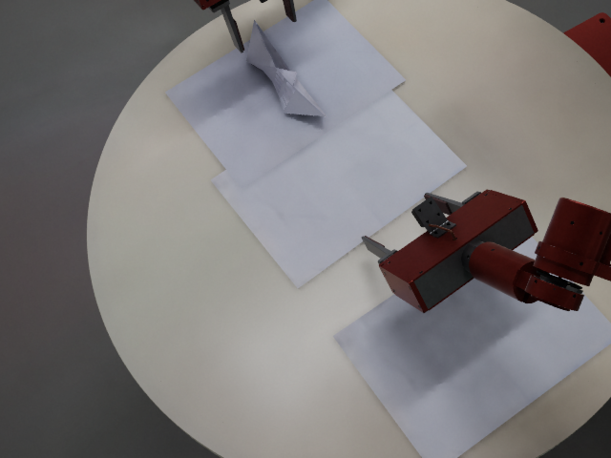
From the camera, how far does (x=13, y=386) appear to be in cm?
172.4

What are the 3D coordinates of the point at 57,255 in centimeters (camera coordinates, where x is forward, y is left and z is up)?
(184.9, 57.5, -6.1)

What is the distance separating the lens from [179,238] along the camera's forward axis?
1.087m

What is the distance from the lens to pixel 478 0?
4.006ft

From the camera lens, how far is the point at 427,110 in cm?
114.5

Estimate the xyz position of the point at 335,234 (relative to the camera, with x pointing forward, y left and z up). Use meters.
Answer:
(1.071, -0.040, -0.007)

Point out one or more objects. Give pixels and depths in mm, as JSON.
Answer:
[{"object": "white paper sheet", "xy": [219, 90], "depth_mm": 1181}, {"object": "white folded paper boat", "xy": [286, 86], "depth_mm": 1137}]

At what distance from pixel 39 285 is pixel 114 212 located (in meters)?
0.802

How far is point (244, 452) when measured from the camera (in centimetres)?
96.1

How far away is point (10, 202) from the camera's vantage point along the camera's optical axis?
6.286 feet

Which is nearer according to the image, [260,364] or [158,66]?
[260,364]

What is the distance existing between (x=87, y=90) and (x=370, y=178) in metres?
1.175

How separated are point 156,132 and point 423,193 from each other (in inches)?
15.58

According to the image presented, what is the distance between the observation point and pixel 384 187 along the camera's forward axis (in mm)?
1096

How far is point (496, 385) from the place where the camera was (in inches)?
38.30

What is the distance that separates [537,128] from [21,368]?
3.986 ft

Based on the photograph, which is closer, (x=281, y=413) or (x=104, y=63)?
(x=281, y=413)
